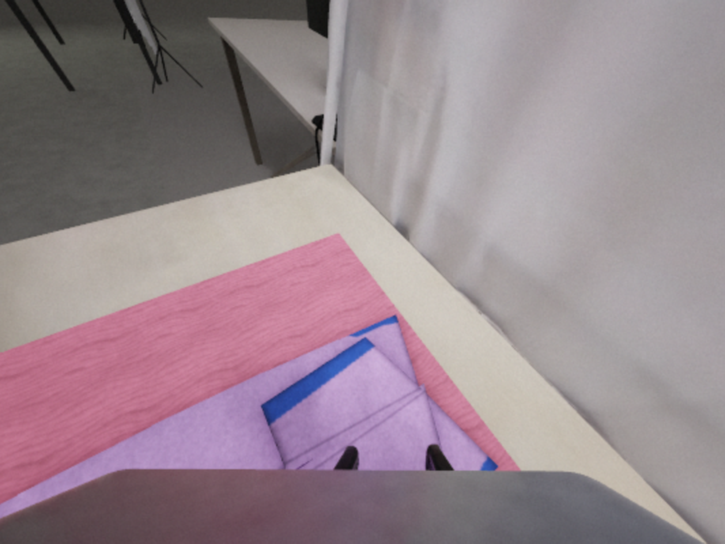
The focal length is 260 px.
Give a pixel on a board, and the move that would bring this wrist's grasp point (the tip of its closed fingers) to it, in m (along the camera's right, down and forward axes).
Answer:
(52, 392), offset (-0.265, -0.002, 0.103)

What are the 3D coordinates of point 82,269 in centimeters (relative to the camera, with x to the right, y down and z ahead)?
(-40.9, -0.1, 43.7)

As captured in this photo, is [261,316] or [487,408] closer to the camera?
[261,316]

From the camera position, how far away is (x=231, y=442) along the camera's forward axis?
0.21 m

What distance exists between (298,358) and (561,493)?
0.818 feet

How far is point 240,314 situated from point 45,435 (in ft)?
0.49

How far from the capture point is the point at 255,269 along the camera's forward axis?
1.071 feet

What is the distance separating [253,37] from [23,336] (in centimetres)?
142.8

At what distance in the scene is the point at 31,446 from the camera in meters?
0.22

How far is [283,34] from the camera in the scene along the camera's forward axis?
4.342 ft

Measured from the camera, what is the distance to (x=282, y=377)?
0.24m

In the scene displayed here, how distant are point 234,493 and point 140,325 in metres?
0.32

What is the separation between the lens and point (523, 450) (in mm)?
304

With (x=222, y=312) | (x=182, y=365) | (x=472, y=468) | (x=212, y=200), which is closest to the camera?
(x=472, y=468)

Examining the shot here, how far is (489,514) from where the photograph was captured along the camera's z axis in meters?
0.02

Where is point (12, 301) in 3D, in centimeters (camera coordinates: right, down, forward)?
(-45.9, 4.0, 40.1)

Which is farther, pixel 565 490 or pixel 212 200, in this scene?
pixel 212 200

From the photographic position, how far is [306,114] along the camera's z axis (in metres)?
0.82
